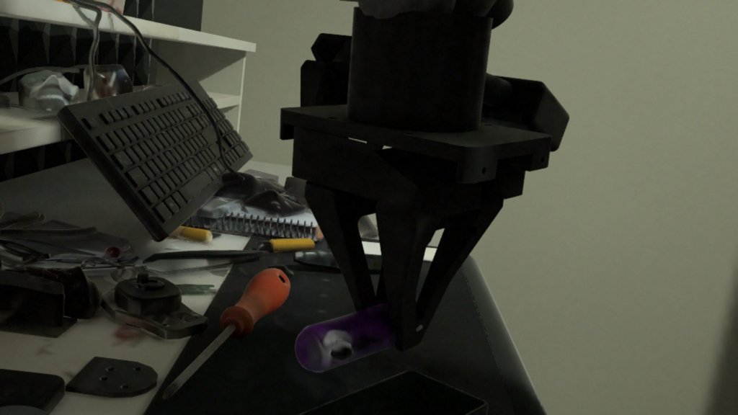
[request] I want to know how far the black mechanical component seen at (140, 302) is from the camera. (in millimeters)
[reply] ~485 millimetres
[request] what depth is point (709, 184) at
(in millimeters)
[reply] ~1759 millimetres
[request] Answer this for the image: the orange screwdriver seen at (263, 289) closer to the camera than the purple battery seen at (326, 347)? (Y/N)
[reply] N
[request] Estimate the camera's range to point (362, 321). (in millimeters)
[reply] ~302 millimetres
